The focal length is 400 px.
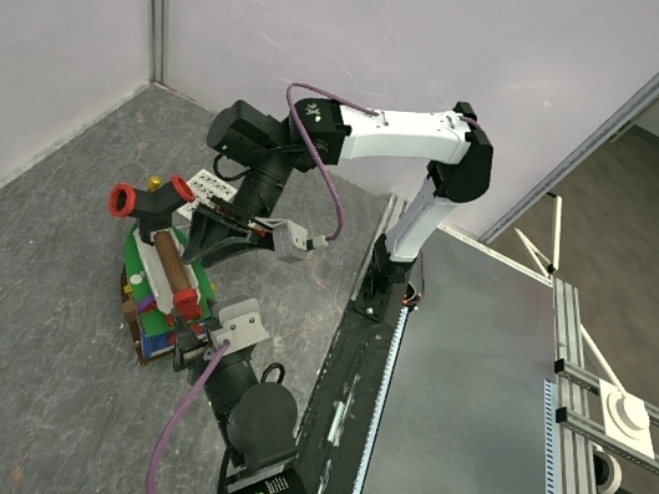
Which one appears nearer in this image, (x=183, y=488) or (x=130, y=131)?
(x=183, y=488)

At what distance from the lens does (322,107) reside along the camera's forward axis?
50.5 centimetres

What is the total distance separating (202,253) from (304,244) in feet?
0.468

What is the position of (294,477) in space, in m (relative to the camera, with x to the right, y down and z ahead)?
(-0.035, 0.233, 0.412)

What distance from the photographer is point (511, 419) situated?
2.762 feet

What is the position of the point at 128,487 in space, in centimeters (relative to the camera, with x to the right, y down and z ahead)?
(-28.6, 34.2, 58.0)

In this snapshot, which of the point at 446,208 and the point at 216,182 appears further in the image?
the point at 216,182

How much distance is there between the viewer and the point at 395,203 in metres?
1.098

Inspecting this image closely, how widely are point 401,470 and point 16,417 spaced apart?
2.002ft

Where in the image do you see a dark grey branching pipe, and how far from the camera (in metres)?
(173,193), 0.582 metres

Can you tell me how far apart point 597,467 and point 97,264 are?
1323mm

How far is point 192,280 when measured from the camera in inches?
24.94

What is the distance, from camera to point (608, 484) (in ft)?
3.479

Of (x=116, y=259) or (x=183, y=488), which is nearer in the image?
(x=183, y=488)

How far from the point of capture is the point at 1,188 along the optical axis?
29.75 inches

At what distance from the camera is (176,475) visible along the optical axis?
0.606 metres

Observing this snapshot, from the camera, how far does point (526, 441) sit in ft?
2.711

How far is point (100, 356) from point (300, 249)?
1.339 ft

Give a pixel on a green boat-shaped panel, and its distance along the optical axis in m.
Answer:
(136, 263), 0.635 m

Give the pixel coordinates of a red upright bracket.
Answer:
[186,302]
